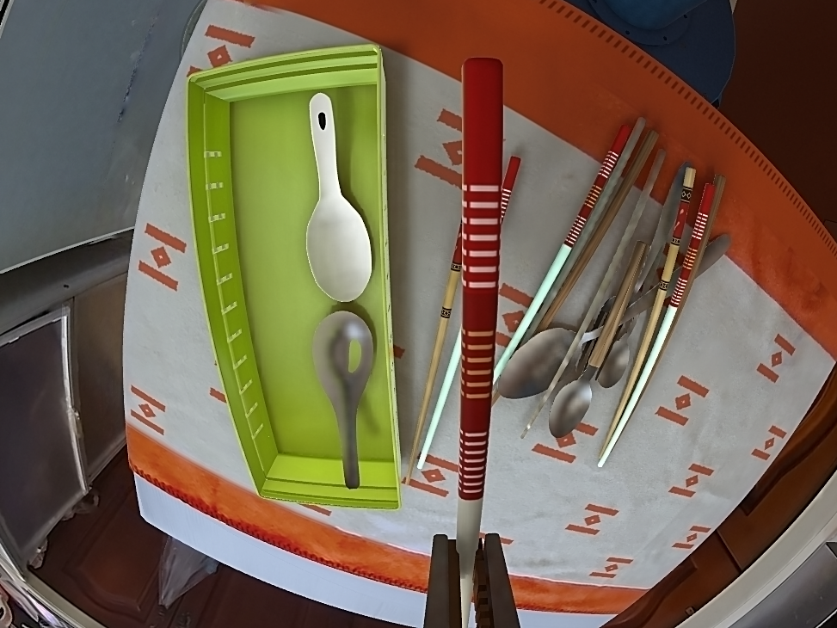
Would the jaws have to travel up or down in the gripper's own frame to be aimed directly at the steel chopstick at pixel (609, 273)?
up
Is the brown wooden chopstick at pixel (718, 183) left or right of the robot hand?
right
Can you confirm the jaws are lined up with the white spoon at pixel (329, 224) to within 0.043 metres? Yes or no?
no
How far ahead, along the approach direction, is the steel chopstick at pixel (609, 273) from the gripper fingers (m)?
0.166
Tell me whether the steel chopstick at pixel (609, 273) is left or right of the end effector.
right
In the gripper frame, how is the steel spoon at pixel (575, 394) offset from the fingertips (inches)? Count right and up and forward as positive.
(3.6, -2.1, 6.5)
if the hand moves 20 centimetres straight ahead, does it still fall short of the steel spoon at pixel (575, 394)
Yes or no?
no
